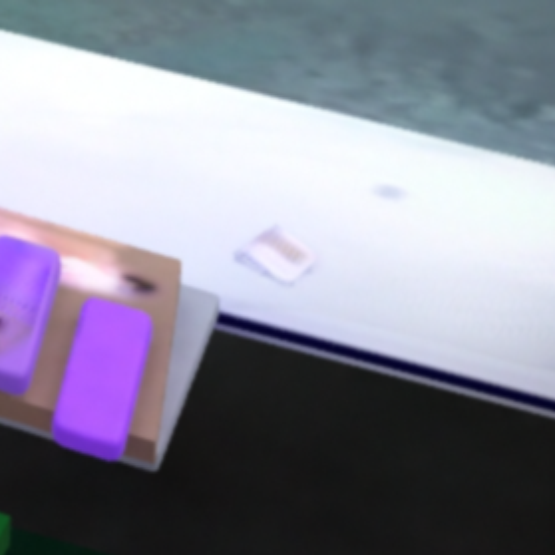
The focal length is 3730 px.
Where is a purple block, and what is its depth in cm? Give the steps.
Position in the image: (104, 347)
Endpoints: (65, 370), (139, 388)
Span in the image = √((139 - 65)² + (388 - 370)²) = 76 px
Actual span ≈ 5.2 cm
Depth = focal length × actual span / span in the image = 3730 × 5.2 / 76 = 255.2 cm
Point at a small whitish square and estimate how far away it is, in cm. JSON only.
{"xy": [281, 245], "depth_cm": 282.2}
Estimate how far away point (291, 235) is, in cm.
282.7
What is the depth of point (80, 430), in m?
2.551
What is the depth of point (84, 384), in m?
2.577
